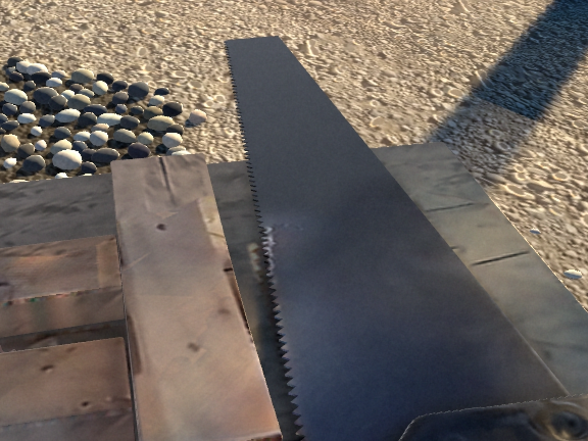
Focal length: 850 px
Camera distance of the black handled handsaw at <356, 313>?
Approx. 14.7 inches
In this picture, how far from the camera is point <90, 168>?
Approx. 73.8 inches
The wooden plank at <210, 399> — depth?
Approx. 11.9 inches
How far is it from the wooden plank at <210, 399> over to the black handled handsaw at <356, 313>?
Approx. 3.7 inches
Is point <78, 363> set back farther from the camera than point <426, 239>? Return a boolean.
False
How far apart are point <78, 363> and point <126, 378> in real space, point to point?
Approx. 0.8 inches
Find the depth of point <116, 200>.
Approx. 15.9 inches
